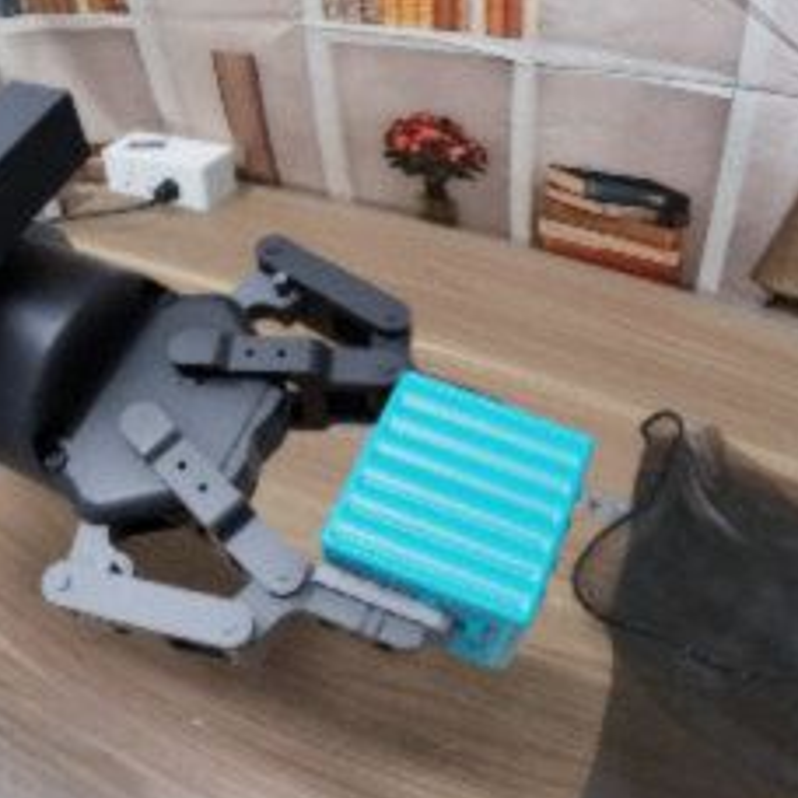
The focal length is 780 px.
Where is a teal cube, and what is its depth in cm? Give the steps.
Pixel: (498, 512)
Opposite edges: (357, 461), (556, 560)
Size in pixels = √((556 − 357)² + (560 − 461)²) = 222 px
Physical size ≈ 5.4 cm
Distance = focal length × physical size / size in pixels = 780 × 5.4 / 222 = 19.0 cm
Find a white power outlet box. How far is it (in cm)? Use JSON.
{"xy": [141, 162], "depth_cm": 72.7}
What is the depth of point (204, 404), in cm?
21.5
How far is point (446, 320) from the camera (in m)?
0.609
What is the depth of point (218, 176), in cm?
73.1
